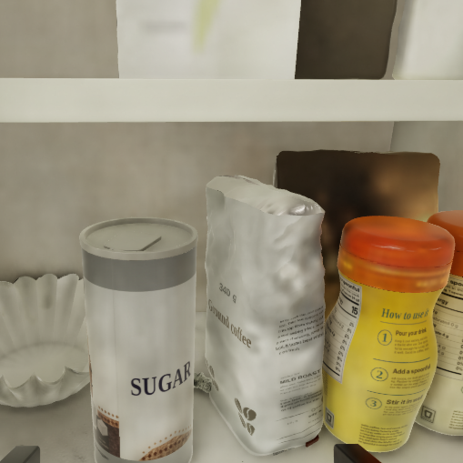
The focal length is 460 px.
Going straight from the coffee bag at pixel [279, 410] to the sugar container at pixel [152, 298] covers 15.0 centimeters.
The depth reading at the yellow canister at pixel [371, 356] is 32.4 centimeters.
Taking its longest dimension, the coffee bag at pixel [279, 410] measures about 20.6 centimeters.
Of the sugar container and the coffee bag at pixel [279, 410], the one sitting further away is the coffee bag.
